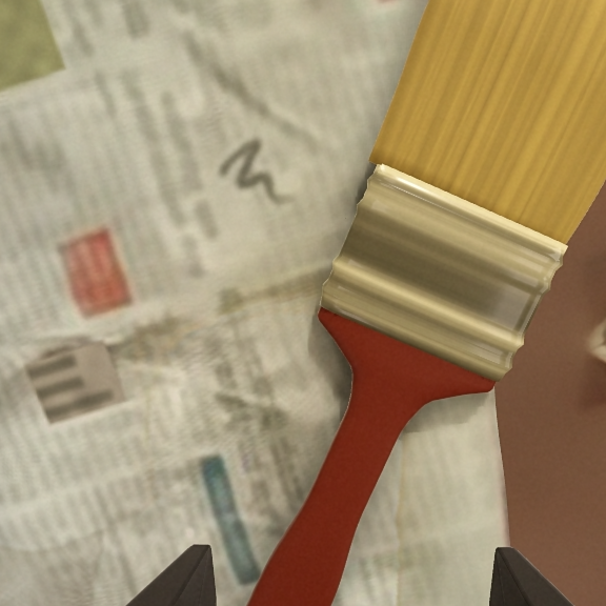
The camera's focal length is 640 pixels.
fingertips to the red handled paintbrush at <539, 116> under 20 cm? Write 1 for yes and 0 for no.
1
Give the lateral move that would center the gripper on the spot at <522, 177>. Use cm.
4 cm to the right
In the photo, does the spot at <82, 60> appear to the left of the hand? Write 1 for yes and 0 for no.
1
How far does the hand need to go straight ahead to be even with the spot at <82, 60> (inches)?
~4 in
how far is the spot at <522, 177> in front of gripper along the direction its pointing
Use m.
~0.08 m
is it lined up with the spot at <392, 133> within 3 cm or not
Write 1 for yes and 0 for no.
0
